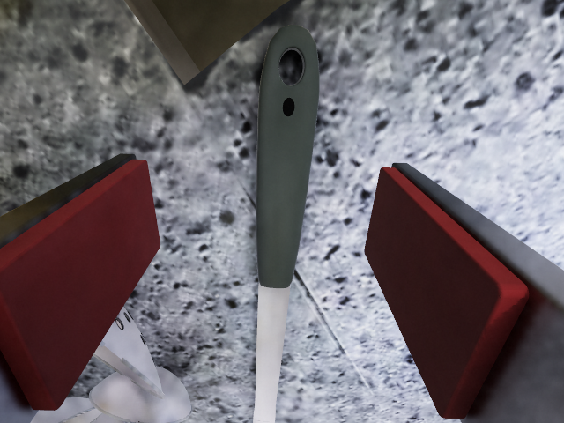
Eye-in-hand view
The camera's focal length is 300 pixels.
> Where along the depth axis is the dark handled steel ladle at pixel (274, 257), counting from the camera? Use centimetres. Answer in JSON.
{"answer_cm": 16.0}
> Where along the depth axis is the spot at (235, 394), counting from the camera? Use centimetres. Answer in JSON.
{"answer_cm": 22.6}
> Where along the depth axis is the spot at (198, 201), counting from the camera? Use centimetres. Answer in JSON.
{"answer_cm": 16.1}
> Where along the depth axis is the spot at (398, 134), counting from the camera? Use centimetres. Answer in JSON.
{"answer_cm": 14.7}
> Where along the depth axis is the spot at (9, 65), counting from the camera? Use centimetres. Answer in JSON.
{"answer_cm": 13.3}
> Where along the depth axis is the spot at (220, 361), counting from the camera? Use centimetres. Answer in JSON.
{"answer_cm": 21.2}
